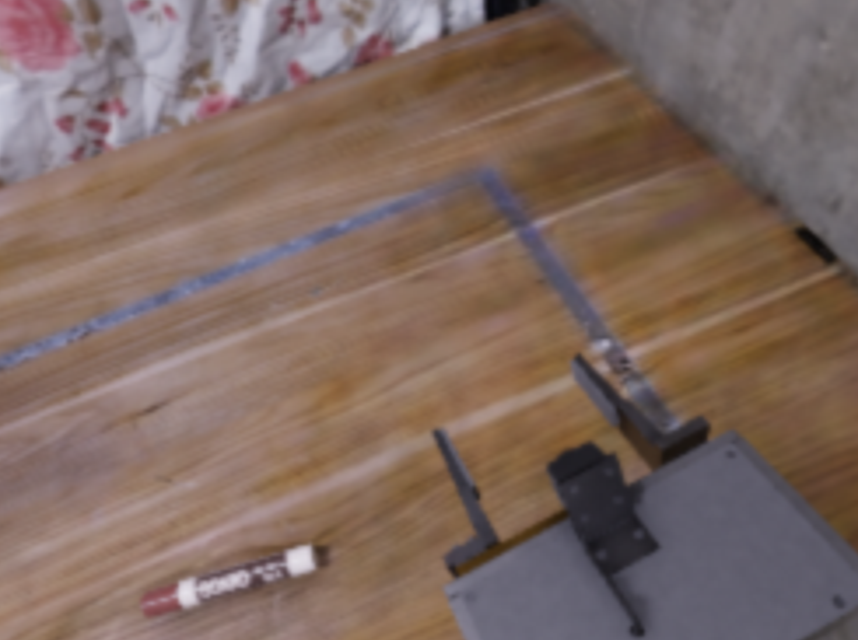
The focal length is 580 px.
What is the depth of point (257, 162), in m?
0.668
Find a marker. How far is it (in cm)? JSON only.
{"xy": [257, 571], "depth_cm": 41.2}
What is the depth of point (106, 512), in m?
0.467
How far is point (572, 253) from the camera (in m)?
0.557
